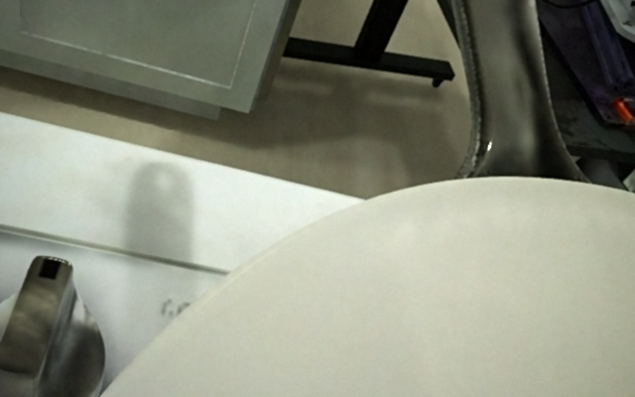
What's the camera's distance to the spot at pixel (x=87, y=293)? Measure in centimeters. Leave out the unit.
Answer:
25.2
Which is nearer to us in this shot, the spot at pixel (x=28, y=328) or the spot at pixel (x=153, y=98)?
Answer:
spot at pixel (x=28, y=328)
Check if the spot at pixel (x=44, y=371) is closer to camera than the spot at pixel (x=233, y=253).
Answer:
Yes
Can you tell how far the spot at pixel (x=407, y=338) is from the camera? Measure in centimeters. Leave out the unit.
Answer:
8.8
